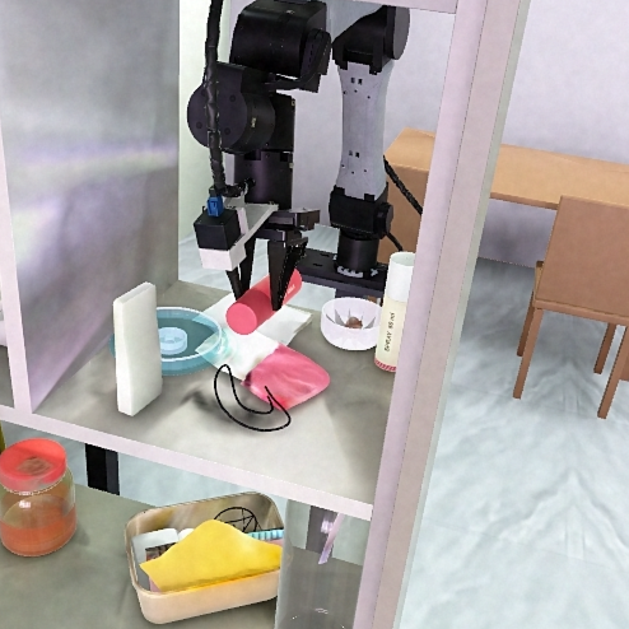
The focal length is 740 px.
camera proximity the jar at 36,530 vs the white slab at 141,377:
the white slab
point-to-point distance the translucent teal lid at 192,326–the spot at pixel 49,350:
170 mm
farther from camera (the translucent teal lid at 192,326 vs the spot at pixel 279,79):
the translucent teal lid at 192,326
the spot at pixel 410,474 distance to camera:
515 mm
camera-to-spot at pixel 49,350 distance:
638 mm
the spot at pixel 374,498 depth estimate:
571 mm
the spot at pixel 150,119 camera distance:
721 mm
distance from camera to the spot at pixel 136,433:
624 mm
